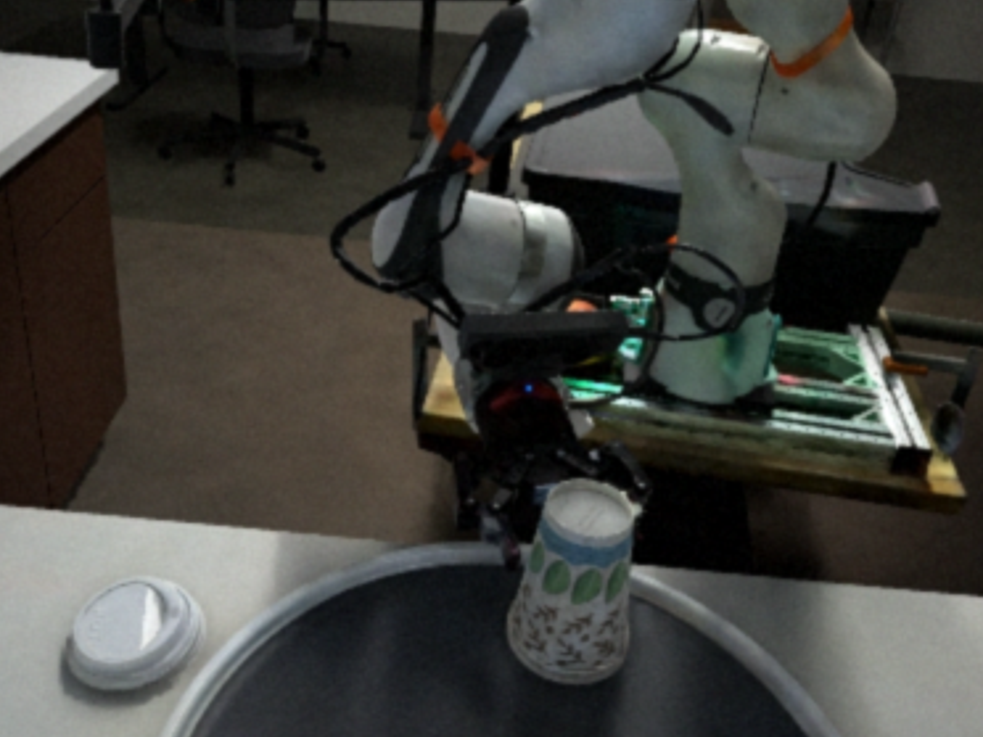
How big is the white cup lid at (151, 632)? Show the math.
Actual span ≈ 9.3 cm
Opposite edges: (68, 632), (205, 632)
Apparent span = 205 - 68 = 137 px
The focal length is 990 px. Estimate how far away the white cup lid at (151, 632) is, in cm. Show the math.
Distance from the camera = focal length · actual span / apparent span = 990 · 9.3 / 137 = 67.2 cm
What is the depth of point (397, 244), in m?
0.802
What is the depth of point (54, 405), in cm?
186.6
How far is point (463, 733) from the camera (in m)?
0.652
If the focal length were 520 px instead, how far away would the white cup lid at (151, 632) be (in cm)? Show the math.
Distance from the camera = focal length · actual span / apparent span = 520 · 9.3 / 137 = 35.3 cm
